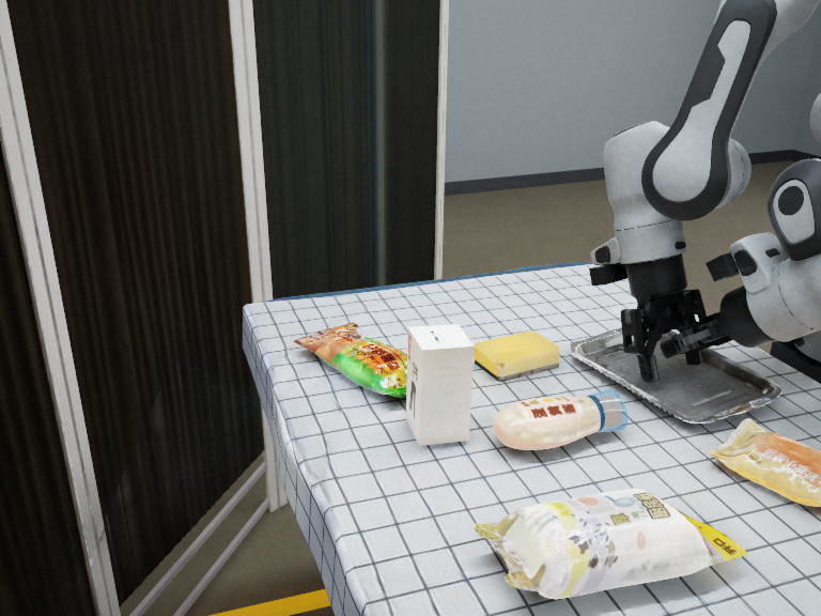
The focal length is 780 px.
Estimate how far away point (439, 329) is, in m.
0.922
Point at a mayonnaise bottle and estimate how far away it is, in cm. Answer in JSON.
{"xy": [576, 419], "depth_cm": 90.8}
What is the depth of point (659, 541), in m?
0.699
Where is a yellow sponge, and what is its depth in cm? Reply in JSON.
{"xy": [530, 356], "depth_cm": 108.6}
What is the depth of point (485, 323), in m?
1.253
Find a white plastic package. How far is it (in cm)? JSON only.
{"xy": [538, 554], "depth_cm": 69.8}
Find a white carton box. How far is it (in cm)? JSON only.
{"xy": [432, 387], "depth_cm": 89.6}
